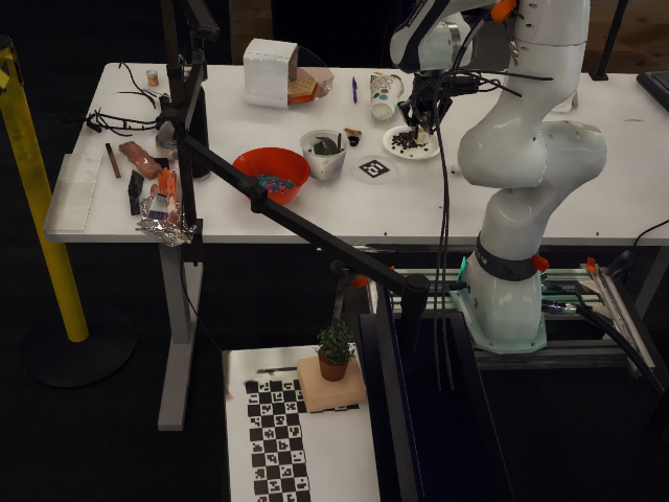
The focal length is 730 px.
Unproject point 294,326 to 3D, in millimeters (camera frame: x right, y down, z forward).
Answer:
(-133, 250, 2406)

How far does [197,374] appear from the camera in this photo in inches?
88.14

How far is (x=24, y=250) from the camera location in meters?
2.616

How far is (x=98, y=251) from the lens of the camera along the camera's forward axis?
2.631m

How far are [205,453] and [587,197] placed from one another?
1.223 metres

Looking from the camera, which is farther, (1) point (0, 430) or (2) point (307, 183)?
(1) point (0, 430)

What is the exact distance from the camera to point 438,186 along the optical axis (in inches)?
67.67

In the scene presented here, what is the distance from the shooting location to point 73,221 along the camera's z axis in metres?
1.556

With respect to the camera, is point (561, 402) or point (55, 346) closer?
point (561, 402)

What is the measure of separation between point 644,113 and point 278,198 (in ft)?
3.629

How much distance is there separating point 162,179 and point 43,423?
0.887 metres

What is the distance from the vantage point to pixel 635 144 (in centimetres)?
189.8

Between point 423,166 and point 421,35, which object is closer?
point 421,35

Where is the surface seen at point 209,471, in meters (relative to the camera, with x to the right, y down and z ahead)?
(-0.342, 0.602, 1.996)

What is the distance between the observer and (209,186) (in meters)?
1.675

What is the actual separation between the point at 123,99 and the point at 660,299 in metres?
1.922

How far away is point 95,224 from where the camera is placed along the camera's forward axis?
155.7 cm
